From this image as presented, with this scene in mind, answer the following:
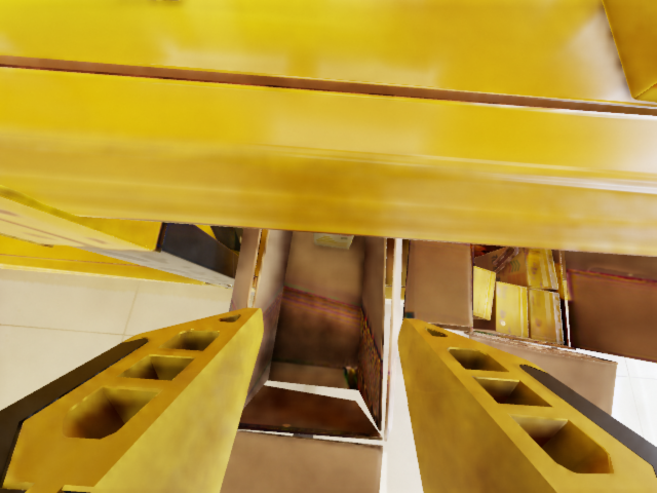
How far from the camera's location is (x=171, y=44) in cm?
6.2

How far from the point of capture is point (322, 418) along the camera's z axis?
0.839 feet

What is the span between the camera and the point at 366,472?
0.21 m

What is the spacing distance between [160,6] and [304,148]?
0.06 meters

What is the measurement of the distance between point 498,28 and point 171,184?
107 mm

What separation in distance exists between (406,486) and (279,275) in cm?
73.7

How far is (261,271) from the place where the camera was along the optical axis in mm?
258

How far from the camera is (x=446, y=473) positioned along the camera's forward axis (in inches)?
2.24

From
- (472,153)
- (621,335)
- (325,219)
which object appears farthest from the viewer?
(621,335)

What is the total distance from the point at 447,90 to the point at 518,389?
7.5cm

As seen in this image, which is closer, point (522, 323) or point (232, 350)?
point (232, 350)

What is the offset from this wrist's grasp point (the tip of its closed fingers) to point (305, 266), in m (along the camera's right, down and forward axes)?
(-0.041, 0.005, 0.318)

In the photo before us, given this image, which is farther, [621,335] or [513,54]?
[621,335]

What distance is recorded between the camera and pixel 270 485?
209 millimetres

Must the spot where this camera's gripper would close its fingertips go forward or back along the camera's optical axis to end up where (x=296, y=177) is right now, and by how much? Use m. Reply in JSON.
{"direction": "back", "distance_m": 0.028}

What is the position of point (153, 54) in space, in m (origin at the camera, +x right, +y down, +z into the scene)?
(-0.045, -0.049, 0.061)

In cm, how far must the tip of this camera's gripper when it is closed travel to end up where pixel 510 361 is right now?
5.6

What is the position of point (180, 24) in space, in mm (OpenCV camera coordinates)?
(-40, -60, 64)

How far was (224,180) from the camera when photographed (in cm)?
6.9

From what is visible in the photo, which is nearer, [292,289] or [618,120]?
[618,120]

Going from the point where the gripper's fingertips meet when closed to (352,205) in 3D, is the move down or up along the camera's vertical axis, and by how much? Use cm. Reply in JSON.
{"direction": "up", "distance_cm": 4.5}

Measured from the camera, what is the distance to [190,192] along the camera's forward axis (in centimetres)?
8.1

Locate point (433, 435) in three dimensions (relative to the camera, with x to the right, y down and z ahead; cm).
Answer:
(2.8, 5.1, 6.3)

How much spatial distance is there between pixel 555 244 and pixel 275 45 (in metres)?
0.14

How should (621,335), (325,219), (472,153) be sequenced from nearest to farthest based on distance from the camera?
1. (472,153)
2. (325,219)
3. (621,335)

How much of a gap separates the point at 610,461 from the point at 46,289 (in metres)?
1.20

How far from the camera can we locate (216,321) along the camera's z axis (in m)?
0.07
